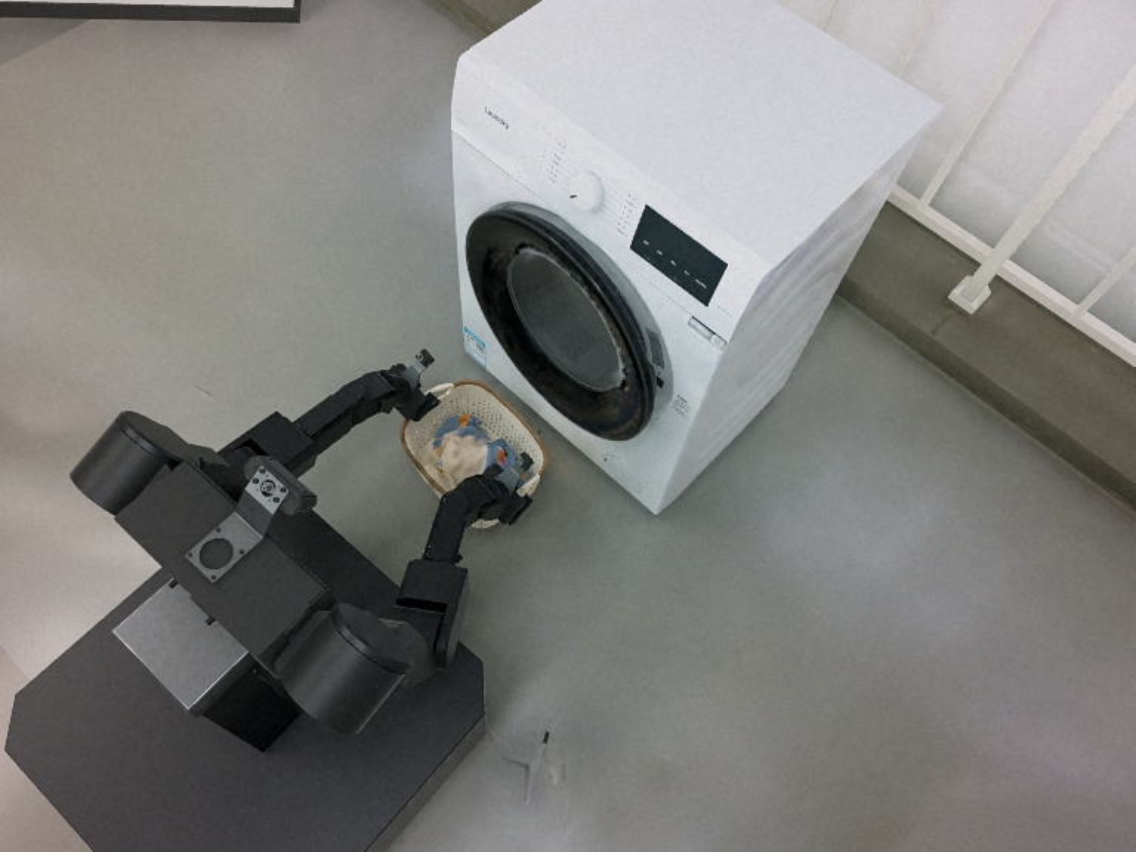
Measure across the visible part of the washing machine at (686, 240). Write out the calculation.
Real span ≈ 79.8 cm
Opposite edges: (452, 94), (818, 322)
Span in pixels = √((818 − 452)² + (322 − 94)²) = 431 px
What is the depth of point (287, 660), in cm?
105.8
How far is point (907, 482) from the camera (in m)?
2.048
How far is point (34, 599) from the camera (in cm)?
178.6
